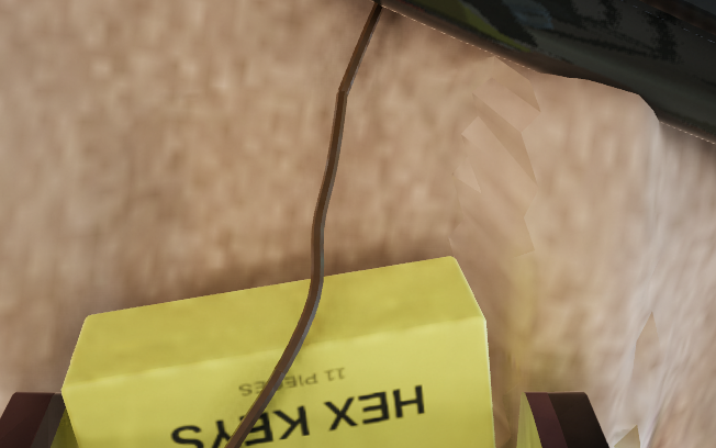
### closer one? the thin dark wire at (302, 334) / pixel (579, 348)
Return JSON.
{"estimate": "thin dark wire at (302, 334)"}

### Which is the closer of the two, pixel (302, 30) or pixel (78, 393)? Return JSON.
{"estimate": "pixel (78, 393)"}

### Which is nearer to us in this shot, pixel (675, 92) or pixel (89, 402)? Return JSON.
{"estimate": "pixel (89, 402)"}

